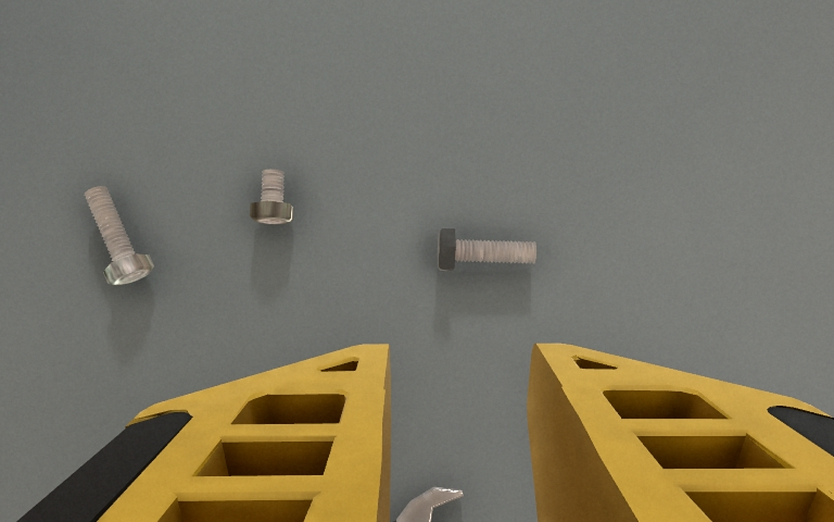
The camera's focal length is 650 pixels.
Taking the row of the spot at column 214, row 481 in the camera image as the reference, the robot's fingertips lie above it.
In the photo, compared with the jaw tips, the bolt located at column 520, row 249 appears higher.
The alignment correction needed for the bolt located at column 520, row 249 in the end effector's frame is 2.0 cm right and 1.9 cm down.
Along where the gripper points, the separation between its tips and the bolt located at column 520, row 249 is 6.9 cm.
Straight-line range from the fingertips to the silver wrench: 7.7 cm.
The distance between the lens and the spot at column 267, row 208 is 16.5 cm.
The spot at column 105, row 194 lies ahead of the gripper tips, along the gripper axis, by 7.9 cm.
